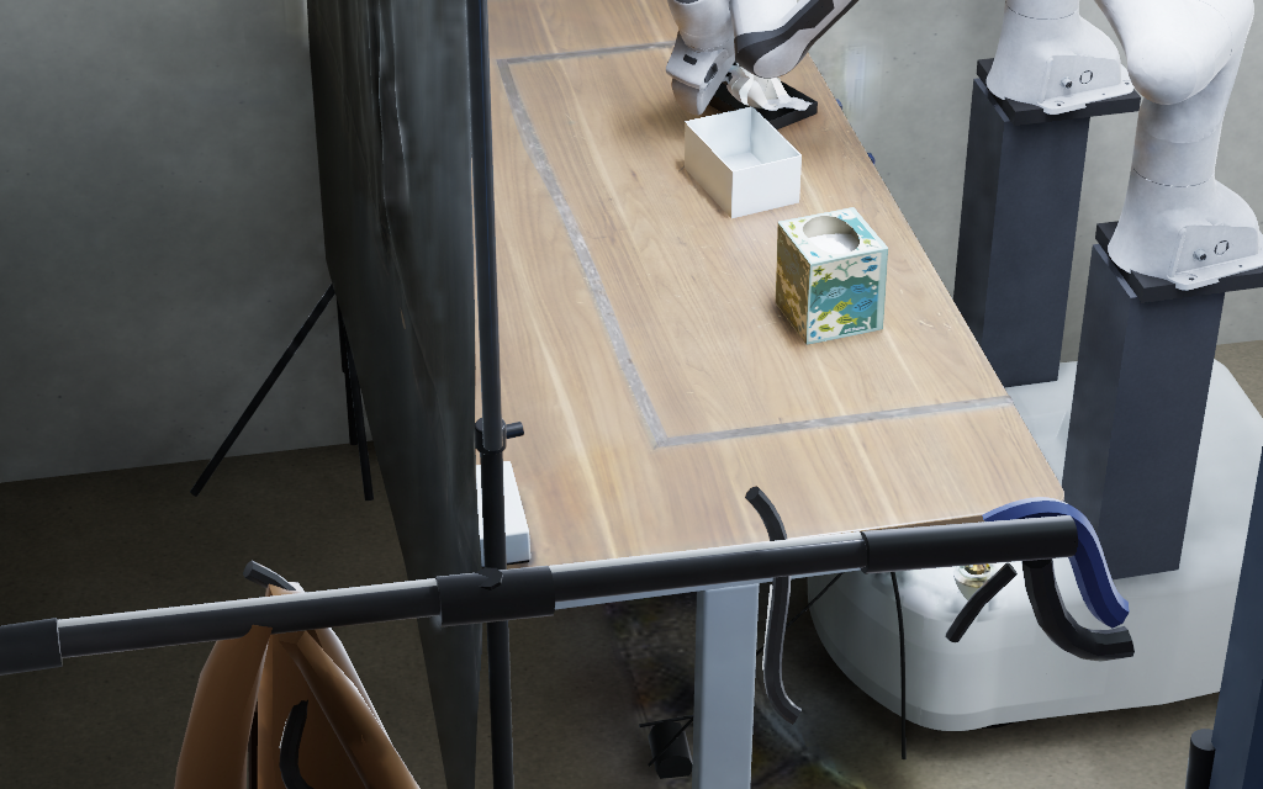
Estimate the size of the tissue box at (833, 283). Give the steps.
Physical size ≈ 16.9 cm
Edges: (820, 213), (843, 337)
Size in pixels = √((843 − 820)² + (337 − 213)²) = 126 px
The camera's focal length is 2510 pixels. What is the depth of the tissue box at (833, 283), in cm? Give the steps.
Distance from the camera = focal length × physical size / size in pixels = 2510 × 16.9 / 126 = 336.7 cm
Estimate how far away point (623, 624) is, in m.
4.188
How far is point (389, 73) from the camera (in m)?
3.153
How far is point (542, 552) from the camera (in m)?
2.960
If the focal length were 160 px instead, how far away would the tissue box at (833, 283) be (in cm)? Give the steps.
Distance from the camera = focal length × physical size / size in pixels = 160 × 16.9 / 126 = 21.5 cm
